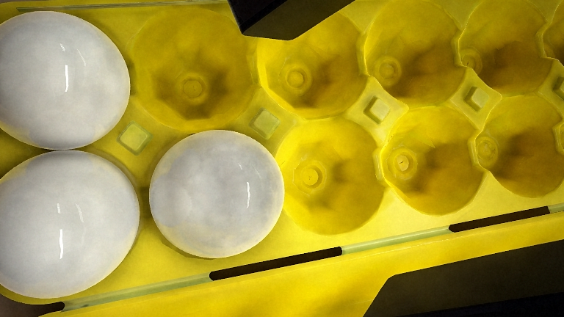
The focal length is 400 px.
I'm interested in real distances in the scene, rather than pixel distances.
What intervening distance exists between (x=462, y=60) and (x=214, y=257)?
161 mm

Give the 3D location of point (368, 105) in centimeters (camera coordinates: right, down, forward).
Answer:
(3.5, -2.2, 16.2)

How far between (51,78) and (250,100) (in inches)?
2.65

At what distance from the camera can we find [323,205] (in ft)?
0.594

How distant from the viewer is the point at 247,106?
5.98 inches

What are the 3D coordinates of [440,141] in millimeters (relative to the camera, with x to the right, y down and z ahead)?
(74, -8, 188)

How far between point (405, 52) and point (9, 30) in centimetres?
16.2

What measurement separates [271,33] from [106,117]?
0.067 meters

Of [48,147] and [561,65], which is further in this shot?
[561,65]

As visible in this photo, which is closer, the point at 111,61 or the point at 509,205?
the point at 111,61

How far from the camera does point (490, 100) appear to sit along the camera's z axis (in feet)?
0.578

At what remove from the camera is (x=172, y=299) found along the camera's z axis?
14.1 cm

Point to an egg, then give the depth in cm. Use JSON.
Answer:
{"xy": [211, 200], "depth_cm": 11.4}

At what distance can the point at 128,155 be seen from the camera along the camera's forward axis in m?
0.141

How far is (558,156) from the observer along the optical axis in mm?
189

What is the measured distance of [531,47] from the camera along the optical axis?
0.195 meters

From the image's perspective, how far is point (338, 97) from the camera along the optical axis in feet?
0.572
